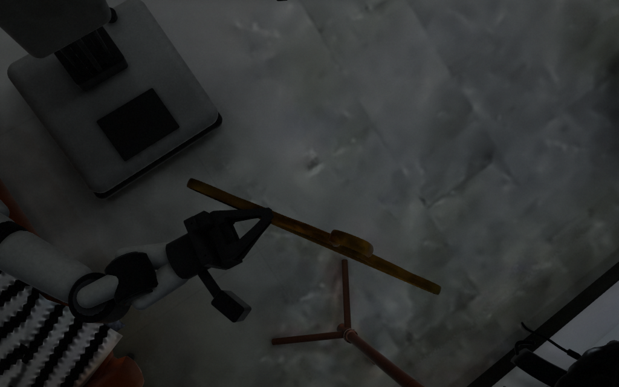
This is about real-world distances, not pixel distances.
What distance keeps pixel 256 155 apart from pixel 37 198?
74.8 centimetres

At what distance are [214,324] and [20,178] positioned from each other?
0.816 metres

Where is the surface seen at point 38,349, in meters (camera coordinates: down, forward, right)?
(0.393, 1.178, -0.685)

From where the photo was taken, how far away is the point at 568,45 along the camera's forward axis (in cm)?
202.6

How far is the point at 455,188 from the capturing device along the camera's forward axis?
6.151ft

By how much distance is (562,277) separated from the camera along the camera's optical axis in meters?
1.953

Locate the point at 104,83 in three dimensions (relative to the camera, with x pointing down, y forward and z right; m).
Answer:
(-0.340, 1.444, -0.634)

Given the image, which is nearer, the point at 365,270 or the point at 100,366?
the point at 100,366

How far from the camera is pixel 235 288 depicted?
167.3 cm

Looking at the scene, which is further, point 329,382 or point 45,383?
point 329,382

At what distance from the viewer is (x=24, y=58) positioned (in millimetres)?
1408

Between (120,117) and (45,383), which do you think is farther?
(120,117)

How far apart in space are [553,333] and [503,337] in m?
0.187

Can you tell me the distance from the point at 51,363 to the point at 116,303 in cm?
78.3

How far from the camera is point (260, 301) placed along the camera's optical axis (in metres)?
1.689

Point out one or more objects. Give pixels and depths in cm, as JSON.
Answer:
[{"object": "brown wooden coat stand", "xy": [343, 331], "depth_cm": 156.9}, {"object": "black backpack", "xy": [592, 362], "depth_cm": 140.2}, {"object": "gold clothes hanger", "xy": [359, 251], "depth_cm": 52.1}]

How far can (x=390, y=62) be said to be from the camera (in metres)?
1.848

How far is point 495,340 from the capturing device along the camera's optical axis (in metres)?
1.873
